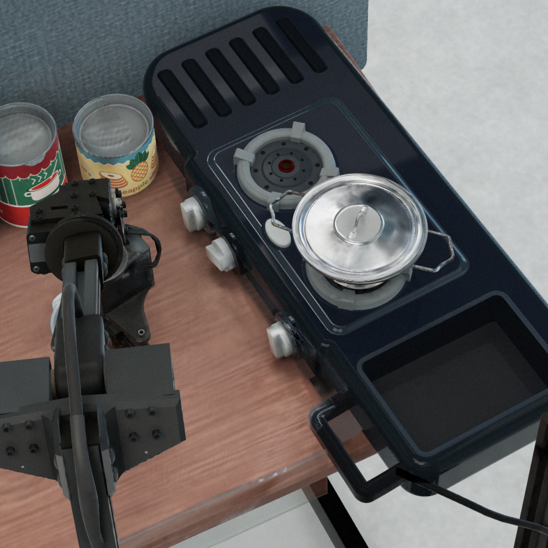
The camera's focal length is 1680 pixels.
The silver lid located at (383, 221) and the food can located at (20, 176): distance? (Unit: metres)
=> 0.29 m
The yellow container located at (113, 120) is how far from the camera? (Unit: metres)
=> 1.39 m
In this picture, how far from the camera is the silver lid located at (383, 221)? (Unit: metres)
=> 1.26 m
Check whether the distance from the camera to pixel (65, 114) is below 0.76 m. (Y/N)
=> N
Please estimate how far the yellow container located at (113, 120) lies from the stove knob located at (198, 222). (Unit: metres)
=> 0.11 m
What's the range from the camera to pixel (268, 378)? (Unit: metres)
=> 1.30 m
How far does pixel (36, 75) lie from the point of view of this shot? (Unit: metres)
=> 1.41 m
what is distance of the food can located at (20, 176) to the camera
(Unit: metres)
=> 1.33 m
